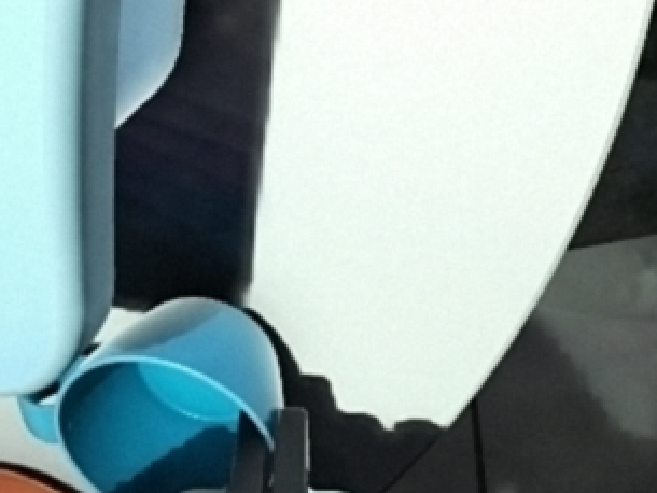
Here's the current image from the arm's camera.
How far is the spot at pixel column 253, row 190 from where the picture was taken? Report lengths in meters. That's 0.172 meters.
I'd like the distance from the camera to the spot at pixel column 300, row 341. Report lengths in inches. 7.5 inches or so.
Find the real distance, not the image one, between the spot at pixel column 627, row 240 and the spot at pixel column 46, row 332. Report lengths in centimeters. I'd say 135.6 centimeters.
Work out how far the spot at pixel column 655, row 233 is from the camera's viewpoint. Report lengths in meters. Maybe 1.245 meters.
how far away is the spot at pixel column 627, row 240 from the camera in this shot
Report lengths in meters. 1.258 meters, roughly.
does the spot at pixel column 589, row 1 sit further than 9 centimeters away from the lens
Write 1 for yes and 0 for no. 1
